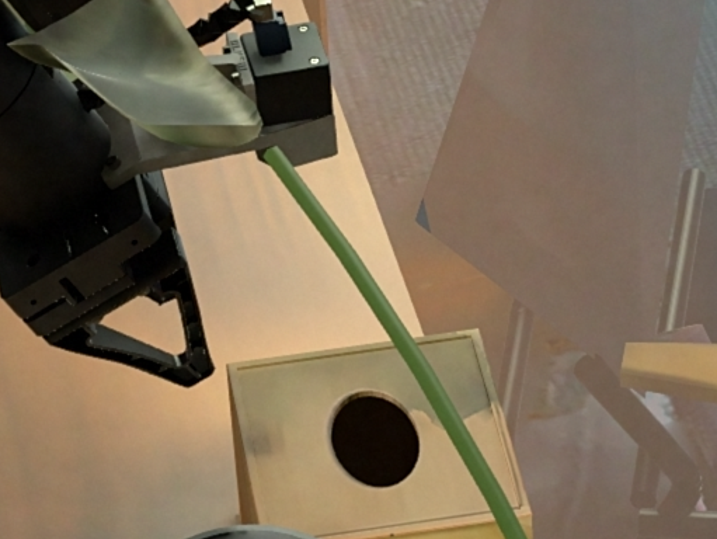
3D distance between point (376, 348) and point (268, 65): 0.25 metres
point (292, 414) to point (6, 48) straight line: 0.29 metres
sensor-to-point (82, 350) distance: 1.28 metres
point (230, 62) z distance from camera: 1.25 metres
